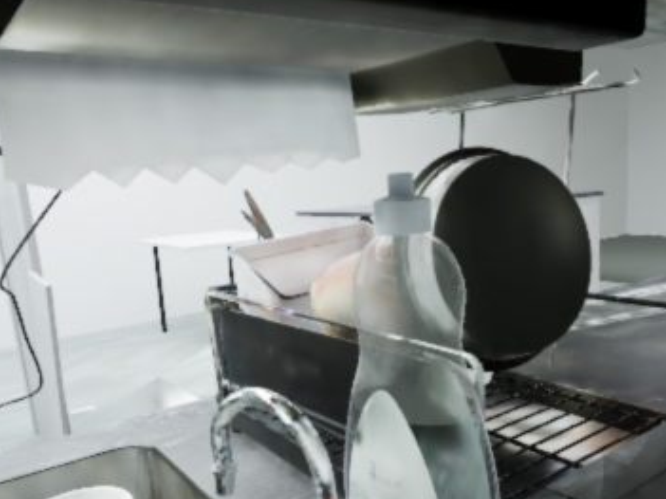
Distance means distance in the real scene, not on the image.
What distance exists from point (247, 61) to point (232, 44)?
0.046 meters

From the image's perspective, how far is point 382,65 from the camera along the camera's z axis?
378 mm

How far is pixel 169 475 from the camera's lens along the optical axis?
67.2 centimetres

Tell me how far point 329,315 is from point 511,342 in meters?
0.161

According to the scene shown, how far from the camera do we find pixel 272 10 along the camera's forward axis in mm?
231

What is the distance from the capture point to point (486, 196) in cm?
44.4

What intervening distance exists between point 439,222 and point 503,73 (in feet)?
0.431

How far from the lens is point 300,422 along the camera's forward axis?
0.334m

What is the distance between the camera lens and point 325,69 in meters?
0.386

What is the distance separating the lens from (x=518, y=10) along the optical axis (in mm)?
255

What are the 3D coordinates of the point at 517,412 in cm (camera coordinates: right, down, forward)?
(20.0, 17.7, 65.1)

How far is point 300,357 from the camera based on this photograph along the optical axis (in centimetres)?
54.3

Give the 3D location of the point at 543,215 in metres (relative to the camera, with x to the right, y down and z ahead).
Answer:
(0.159, -0.025, 0.462)
